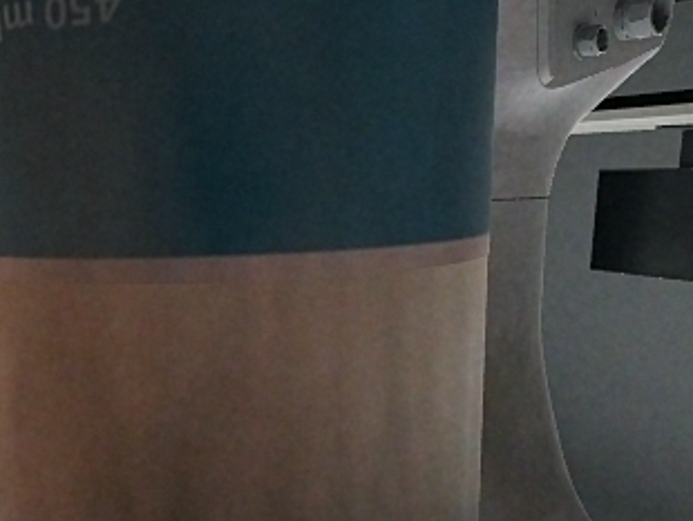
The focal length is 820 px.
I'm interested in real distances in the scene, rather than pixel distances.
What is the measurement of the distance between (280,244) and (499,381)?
1.291 ft

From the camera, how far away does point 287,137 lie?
0.249ft

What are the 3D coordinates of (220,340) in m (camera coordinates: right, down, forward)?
(-0.012, 0.008, 0.076)

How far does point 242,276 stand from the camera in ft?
0.25

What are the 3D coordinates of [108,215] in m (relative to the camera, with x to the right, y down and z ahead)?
(-0.022, -0.004, 0.075)

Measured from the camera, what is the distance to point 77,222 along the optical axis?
0.08 metres

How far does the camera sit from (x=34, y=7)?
2.96 inches

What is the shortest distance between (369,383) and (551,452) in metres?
0.40

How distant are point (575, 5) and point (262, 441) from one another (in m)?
0.42

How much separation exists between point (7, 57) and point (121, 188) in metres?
0.02

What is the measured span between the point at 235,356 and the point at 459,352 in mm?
27

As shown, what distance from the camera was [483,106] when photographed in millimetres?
93

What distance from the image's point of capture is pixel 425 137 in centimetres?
8.4

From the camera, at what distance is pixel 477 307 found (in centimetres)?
9.6

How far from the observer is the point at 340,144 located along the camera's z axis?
7.8cm

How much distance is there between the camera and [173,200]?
0.244 ft

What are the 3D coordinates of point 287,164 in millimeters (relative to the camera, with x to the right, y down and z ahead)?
(-6, -9, 76)
